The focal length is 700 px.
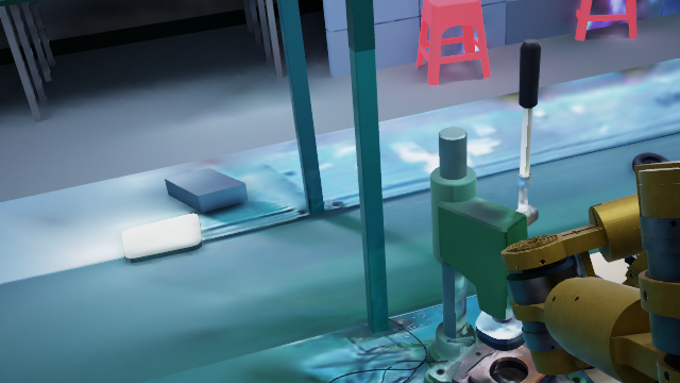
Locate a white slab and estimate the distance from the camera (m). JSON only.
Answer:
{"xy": [138, 243], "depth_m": 1.503}

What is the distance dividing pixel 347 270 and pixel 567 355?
25.49 inches

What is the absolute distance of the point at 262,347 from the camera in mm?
1202

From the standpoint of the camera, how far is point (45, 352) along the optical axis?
1243 millimetres

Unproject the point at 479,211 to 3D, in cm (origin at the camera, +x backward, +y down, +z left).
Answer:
(-92.4, 2.6, -18.4)

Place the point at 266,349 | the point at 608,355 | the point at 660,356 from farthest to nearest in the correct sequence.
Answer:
the point at 266,349, the point at 608,355, the point at 660,356

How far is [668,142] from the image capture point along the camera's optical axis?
1714mm

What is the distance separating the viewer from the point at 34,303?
137.4 centimetres

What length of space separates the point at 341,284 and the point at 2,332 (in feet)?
2.09

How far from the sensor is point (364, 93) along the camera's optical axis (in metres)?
0.99

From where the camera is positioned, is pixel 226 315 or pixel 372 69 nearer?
pixel 372 69

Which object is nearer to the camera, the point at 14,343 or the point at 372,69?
the point at 372,69

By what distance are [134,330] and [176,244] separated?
10.04 inches

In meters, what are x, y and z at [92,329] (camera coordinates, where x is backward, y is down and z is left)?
(-1.288, 0.253, 0.454)

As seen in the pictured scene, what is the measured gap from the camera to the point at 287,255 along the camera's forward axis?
1.44m

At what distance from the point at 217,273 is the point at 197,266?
2.22 inches

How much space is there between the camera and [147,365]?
46.84 inches

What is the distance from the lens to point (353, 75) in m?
0.98

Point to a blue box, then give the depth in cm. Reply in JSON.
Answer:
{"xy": [201, 193], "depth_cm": 160.3}
